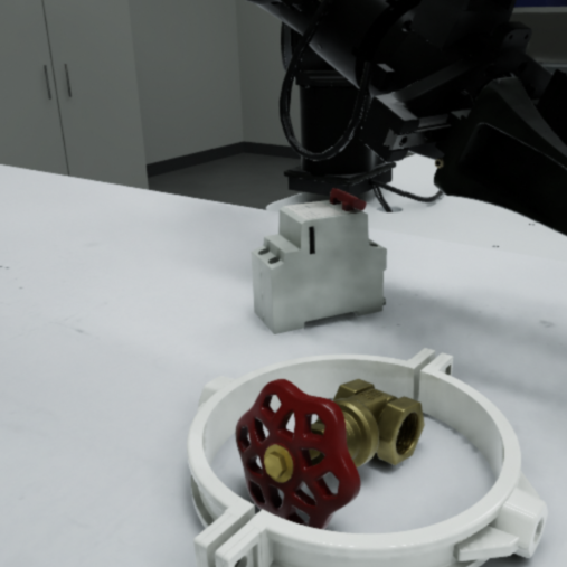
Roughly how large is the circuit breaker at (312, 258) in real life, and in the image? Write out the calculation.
Actual size ≈ 7.7 cm
Edges: (251, 272), (379, 244)
Size in the image = √((379 − 251)² + (272 − 244)²) = 131 px
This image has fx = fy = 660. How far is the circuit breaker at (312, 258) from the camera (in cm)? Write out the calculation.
Distance = focal length × actual size / size in the image = 660 × 7.7 / 131 = 38.8 cm
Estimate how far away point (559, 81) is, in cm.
29.8
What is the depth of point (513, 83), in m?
0.27
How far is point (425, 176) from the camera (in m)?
0.78
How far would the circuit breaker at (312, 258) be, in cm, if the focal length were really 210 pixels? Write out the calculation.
Distance = focal length × actual size / size in the image = 210 × 7.7 / 131 = 12.3 cm
